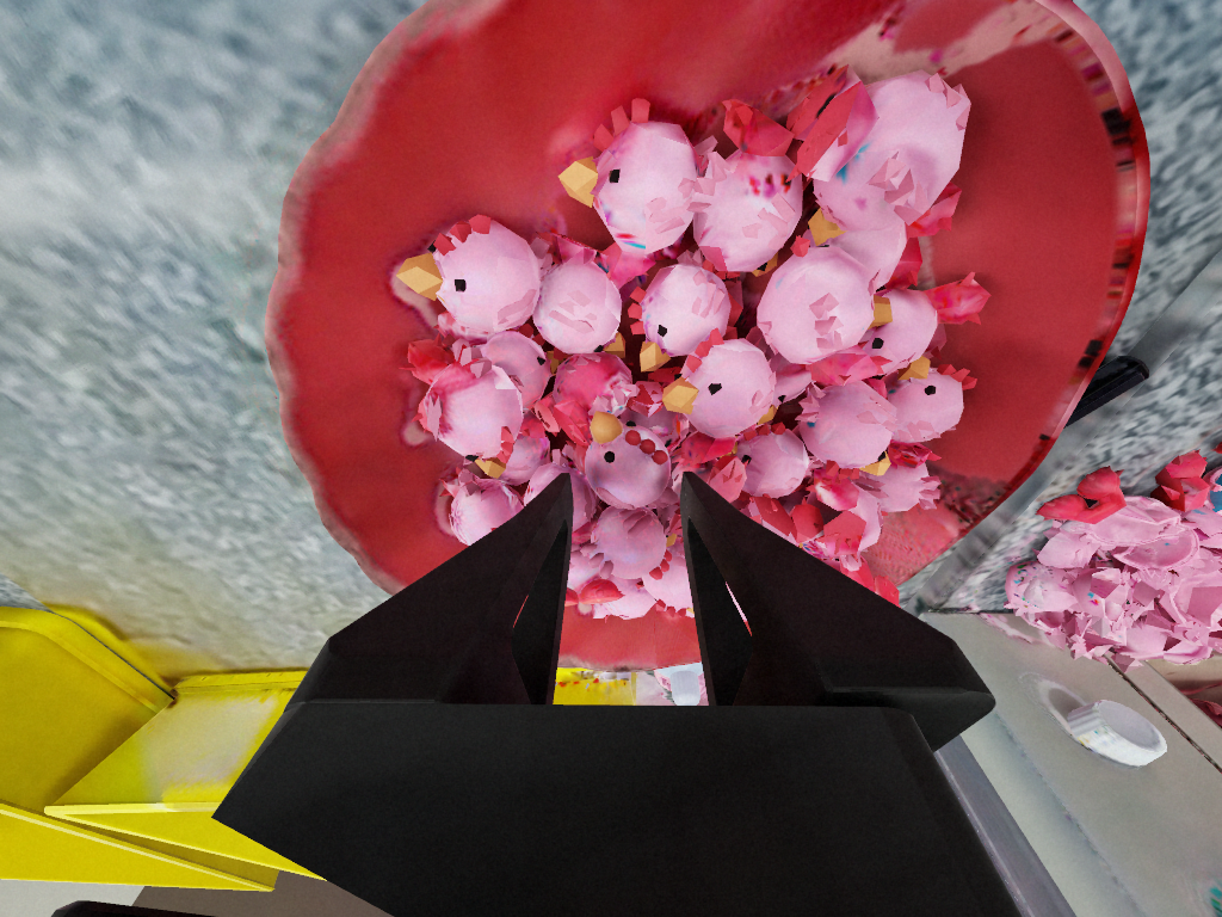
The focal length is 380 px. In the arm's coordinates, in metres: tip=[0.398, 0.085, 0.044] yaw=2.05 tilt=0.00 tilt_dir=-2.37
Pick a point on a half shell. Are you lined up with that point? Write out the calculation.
Half shell: at (1146, 528)
Spot straight below the gripper: (625, 446)
Offset right in the image ~ 0.253 m
Offset up in the image ~ -0.066 m
Image right, in the arm's axes = (cos(yaw), sin(yaw)) = (cos(2.05), sin(2.05)) = (-0.461, 0.887)
Image up, in the arm's axes = (-sin(yaw), cos(yaw)) = (-0.887, -0.461)
Move = offset right * image right + offset up * image up = 0.253 * (-0.461, 0.887) + (-0.066) * (-0.887, -0.461) = (-0.058, 0.255) m
New position = tip + move = (0.398, 0.085) + (-0.058, 0.255) = (0.340, 0.340) m
Length of the move = sqrt((-0.058)**2 + 0.255**2) = 0.262 m
Lined up (within 0.02 m)? 0.262 >= 0.02, so no
